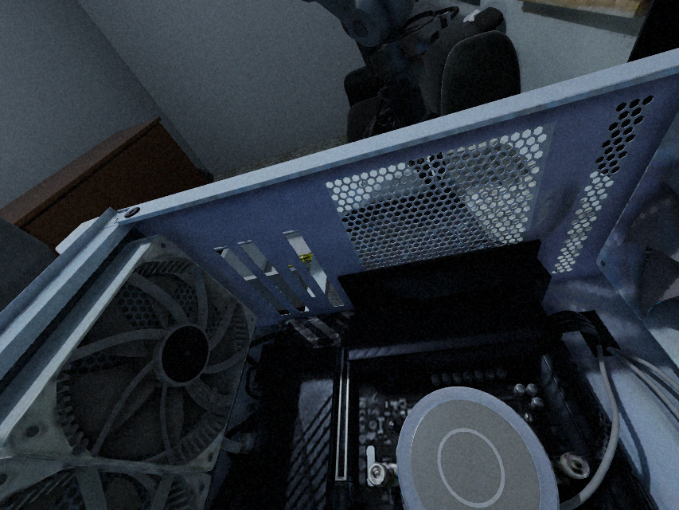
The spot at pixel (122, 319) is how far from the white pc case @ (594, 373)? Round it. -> 0.32 m.
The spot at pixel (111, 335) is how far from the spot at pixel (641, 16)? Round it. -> 0.75 m.
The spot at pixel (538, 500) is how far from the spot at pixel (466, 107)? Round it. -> 0.95 m.
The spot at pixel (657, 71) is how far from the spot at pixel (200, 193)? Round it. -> 0.23 m.
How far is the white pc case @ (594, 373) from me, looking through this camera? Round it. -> 0.17 m.
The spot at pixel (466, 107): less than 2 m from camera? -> Yes.
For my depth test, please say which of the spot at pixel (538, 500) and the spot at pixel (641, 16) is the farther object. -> The spot at pixel (641, 16).
